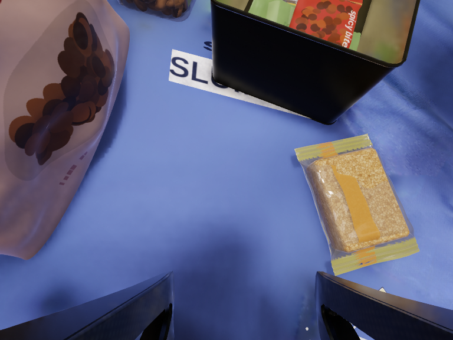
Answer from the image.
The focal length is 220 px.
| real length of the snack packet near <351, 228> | 0.101 m |
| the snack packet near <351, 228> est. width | 0.060 m |
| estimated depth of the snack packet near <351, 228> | 0.161 m |
